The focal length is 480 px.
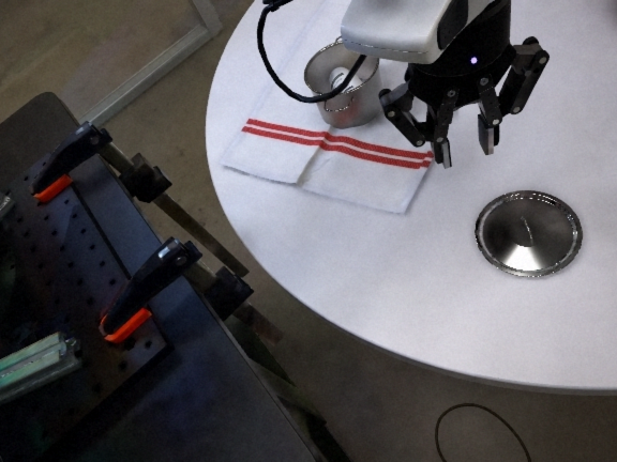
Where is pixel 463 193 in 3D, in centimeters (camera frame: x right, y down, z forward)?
(17.3, -4.2, 53.2)

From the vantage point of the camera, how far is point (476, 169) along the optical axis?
0.542 meters

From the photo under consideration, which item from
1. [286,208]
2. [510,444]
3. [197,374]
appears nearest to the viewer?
[197,374]

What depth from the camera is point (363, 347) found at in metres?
1.231

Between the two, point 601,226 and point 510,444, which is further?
point 510,444

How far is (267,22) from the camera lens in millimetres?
798

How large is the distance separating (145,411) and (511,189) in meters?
0.418

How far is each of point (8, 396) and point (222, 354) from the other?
17.9 cm

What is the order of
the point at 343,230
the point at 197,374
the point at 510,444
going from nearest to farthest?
the point at 197,374
the point at 343,230
the point at 510,444

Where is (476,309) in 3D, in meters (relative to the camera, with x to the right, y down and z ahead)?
(0.164, 0.077, 0.466)

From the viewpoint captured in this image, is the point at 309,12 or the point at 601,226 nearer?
the point at 601,226

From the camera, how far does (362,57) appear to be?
36.3 centimetres

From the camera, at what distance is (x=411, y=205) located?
1.785 ft

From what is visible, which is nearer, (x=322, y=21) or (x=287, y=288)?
(x=287, y=288)

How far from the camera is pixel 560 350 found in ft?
1.398

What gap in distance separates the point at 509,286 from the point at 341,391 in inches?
32.00

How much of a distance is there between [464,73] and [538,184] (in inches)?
8.92

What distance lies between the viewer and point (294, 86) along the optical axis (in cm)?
69.8

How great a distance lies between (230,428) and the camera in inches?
13.29

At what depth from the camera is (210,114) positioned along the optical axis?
727 mm

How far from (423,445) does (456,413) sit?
105 millimetres

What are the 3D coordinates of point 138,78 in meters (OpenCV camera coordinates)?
(-0.724, -0.652, 2.039)

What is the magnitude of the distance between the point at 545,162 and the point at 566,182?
33 mm
